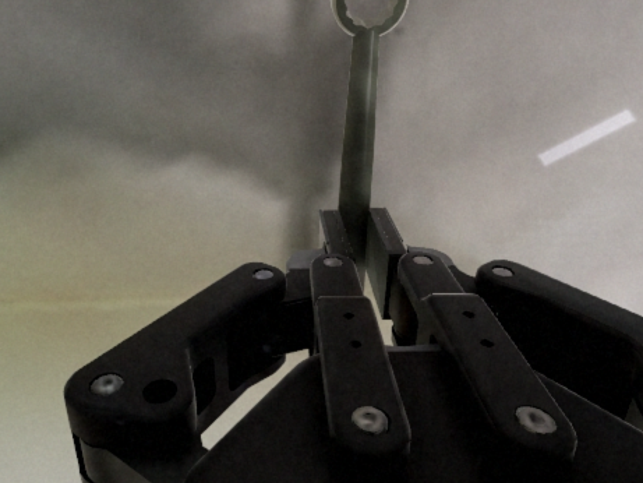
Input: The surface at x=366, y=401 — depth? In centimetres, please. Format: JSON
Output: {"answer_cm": 8.2}
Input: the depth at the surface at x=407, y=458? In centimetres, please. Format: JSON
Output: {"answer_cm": 7.9}
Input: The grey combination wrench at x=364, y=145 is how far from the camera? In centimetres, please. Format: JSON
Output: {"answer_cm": 15.8}
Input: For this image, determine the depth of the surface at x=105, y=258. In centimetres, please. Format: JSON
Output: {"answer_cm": 20.9}
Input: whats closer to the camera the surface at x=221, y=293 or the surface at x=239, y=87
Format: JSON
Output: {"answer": "surface at x=221, y=293"}
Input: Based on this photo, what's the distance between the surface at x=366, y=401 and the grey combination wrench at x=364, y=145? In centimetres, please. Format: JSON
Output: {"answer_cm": 9.4}
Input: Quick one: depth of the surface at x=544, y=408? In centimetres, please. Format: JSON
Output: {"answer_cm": 8.4}
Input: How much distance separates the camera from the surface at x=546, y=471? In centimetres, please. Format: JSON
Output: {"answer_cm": 7.8}
